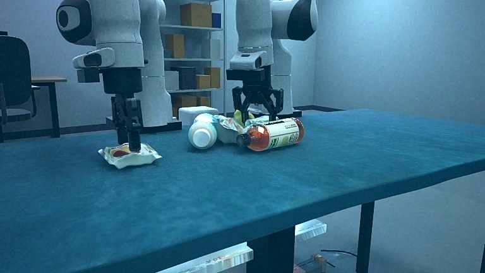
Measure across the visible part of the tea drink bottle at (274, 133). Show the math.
Actual size ≈ 6.4 cm
Edges: (272, 121), (277, 147)
Size in the image = √((277 - 272)² + (147 - 121)²) = 26 px
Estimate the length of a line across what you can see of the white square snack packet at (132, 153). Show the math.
Actual size ≈ 10.8 cm
Edges: (105, 159), (154, 150)
Size in the image = √((154 - 105)² + (159 - 150)²) = 50 px
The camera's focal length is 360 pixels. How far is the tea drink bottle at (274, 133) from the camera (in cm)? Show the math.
Distance = focal length × actual size / size in the image = 360 × 6.4 / 26 = 88.6 cm
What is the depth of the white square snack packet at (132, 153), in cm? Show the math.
Distance = focal length × actual size / size in the image = 360 × 10.8 / 50 = 77.8 cm
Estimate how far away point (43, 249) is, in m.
0.414
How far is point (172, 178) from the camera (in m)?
0.661
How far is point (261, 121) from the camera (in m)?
0.943
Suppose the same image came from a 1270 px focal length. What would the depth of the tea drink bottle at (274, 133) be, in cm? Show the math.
Distance = focal length × actual size / size in the image = 1270 × 6.4 / 26 = 312.6 cm
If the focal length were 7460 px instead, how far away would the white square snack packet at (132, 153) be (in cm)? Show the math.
Distance = focal length × actual size / size in the image = 7460 × 10.8 / 50 = 1611.4 cm
